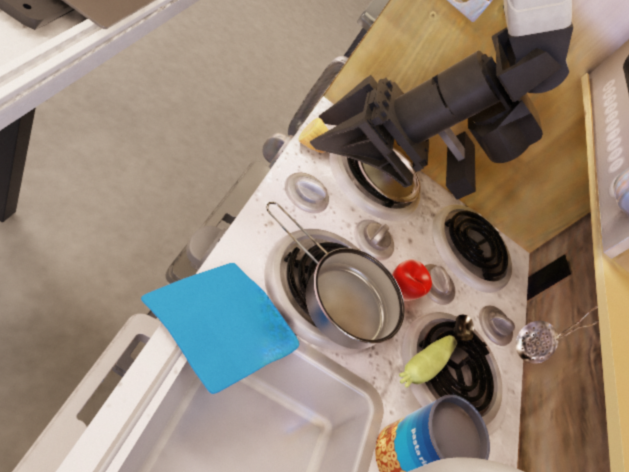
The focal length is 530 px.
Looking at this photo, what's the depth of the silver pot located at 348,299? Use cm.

51.8

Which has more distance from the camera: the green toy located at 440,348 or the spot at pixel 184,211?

spot at pixel 184,211

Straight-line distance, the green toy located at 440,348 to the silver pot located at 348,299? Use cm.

10.8

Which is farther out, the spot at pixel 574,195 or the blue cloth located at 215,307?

spot at pixel 574,195

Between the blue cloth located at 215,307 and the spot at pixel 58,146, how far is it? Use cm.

91.1

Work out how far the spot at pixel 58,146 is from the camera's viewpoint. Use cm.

121.0

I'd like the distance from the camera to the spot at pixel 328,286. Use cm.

51.5

